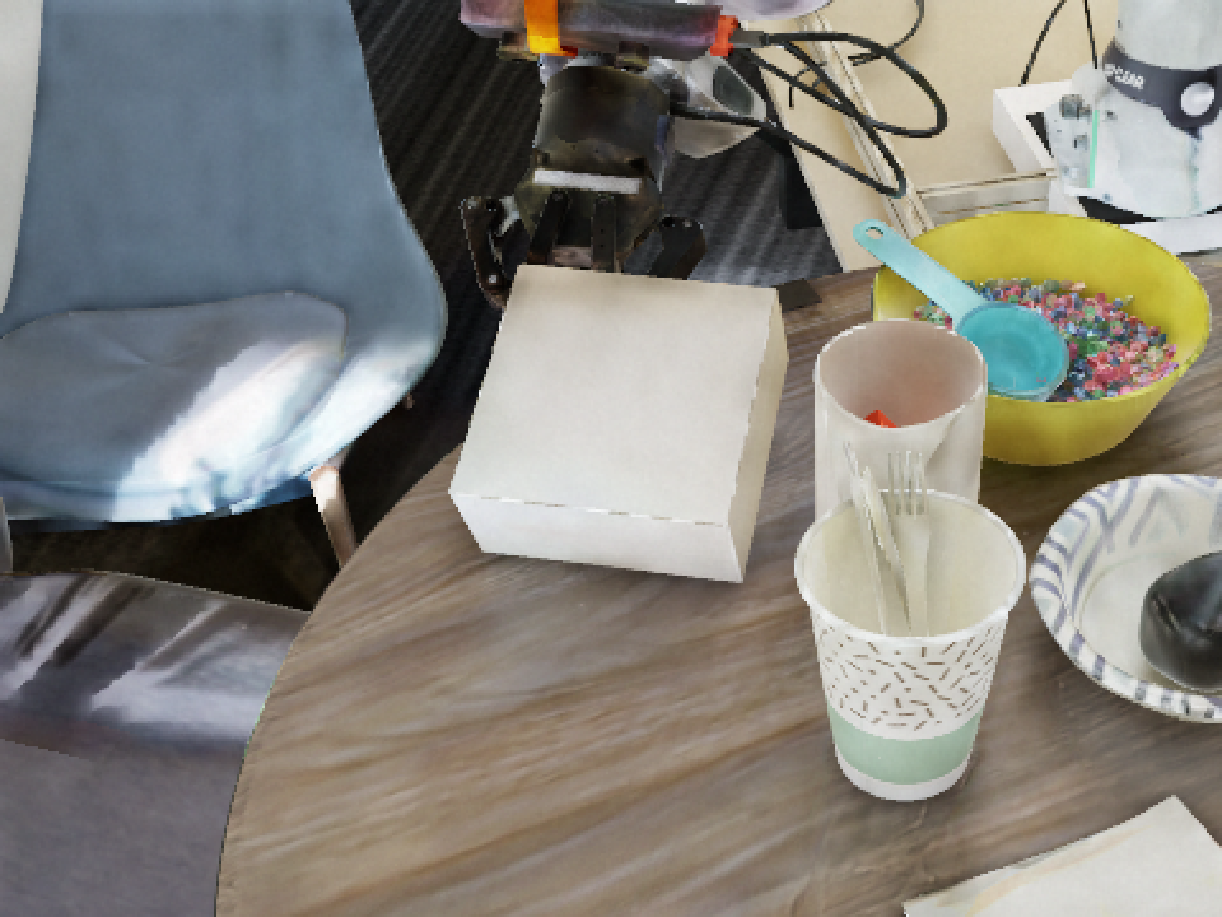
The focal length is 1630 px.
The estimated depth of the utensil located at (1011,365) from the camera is eight hundred seventy-two millimetres.
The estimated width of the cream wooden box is one hundred forty-two millimetres.
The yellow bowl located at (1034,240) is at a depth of nine hundred sixteen millimetres.
